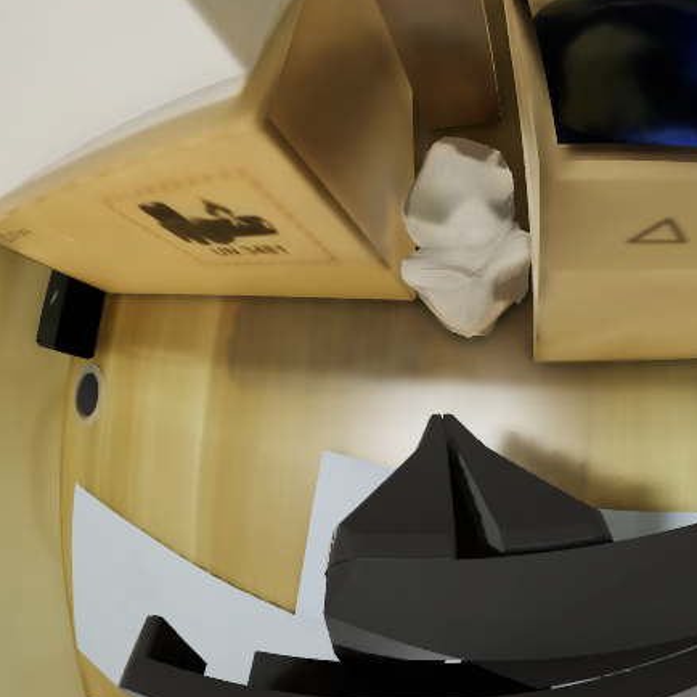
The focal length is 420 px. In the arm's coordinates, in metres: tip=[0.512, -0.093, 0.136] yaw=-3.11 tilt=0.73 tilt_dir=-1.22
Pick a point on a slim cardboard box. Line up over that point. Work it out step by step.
Slim cardboard box: pixel (429, 28)
Going straight down, the gripper lands at: (472, 430)
Error right in the image ≈ 0.000 m
Error up in the image ≈ 0.205 m
Image right, in the arm's axes = (cos(yaw), sin(yaw)) = (cos(-3.11), sin(-3.11)) = (-1.000, -0.032)
Image up, in the arm's axes = (-sin(yaw), cos(yaw)) = (0.032, -1.000)
Move = error right × image right + error up × image up = 0.000 × (-1.000, -0.032) + 0.205 × (0.032, -1.000) = (0.007, -0.205) m
New position = tip + move = (0.512, -0.093) + (0.007, -0.205) = (0.519, -0.298) m
Length of the move = √(0.007² + (-0.205)²) = 0.205 m
Lined up before the move (within 0.02 m)? 0.205 ≥ 0.02, so no
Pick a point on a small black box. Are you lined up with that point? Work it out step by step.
Small black box: pixel (73, 333)
Going straight down, the gripper lands at: (472, 430)
Error right in the image ≈ -0.352 m
Error up in the image ≈ 0.066 m
Image right, in the arm's axes = (cos(yaw), sin(yaw)) = (cos(-3.11), sin(-3.11)) = (-1.000, -0.032)
Image up, in the arm's axes = (-sin(yaw), cos(yaw)) = (0.032, -1.000)
Move = error right × image right + error up × image up = -0.352 × (-1.000, -0.032) + 0.066 × (0.032, -1.000) = (0.354, -0.055) m
New position = tip + move = (0.512, -0.093) + (0.354, -0.055) = (0.866, -0.148) m
Length of the move = √(0.354² + (-0.055)²) = 0.358 m
Lined up (within 0.02 m)? 0.358 ≥ 0.02, so no
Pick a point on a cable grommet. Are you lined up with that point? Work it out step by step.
Cable grommet: pixel (90, 397)
Going straight down, the gripper lands at: (472, 430)
Error right in the image ≈ -0.350 m
Error up in the image ≈ 0.010 m
Image right, in the arm's axes = (cos(yaw), sin(yaw)) = (cos(-3.11), sin(-3.11)) = (-1.000, -0.032)
Image up, in the arm's axes = (-sin(yaw), cos(yaw)) = (0.032, -1.000)
Move = error right × image right + error up × image up = -0.350 × (-1.000, -0.032) + 0.010 × (0.032, -1.000) = (0.350, 0.001) m
New position = tip + move = (0.512, -0.093) + (0.350, 0.001) = (0.862, -0.092) m
Length of the move = √(0.350² + 0.001²) = 0.350 m
Lined up (within 0.02 m)? 0.350 ≥ 0.02, so no
